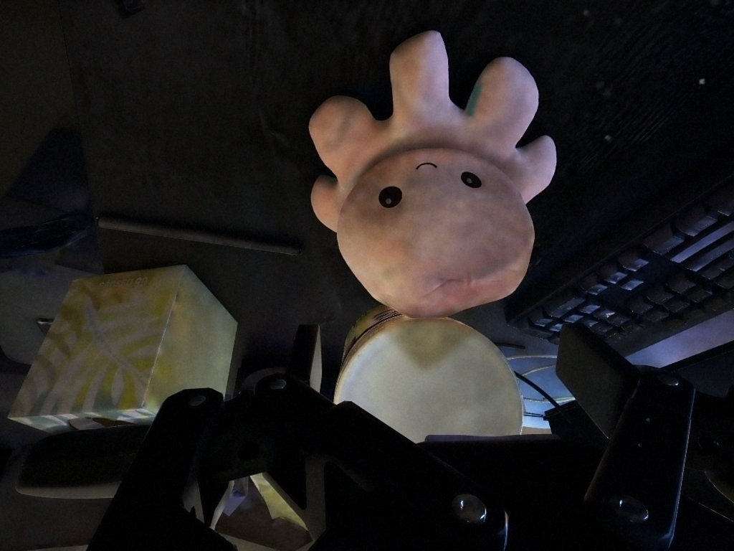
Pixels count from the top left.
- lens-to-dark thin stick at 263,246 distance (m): 0.355
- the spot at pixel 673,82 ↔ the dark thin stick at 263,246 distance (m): 0.299
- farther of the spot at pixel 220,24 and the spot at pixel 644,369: spot at pixel 220,24
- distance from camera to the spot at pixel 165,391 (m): 0.332
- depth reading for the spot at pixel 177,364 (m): 0.352
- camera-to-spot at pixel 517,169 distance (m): 0.257
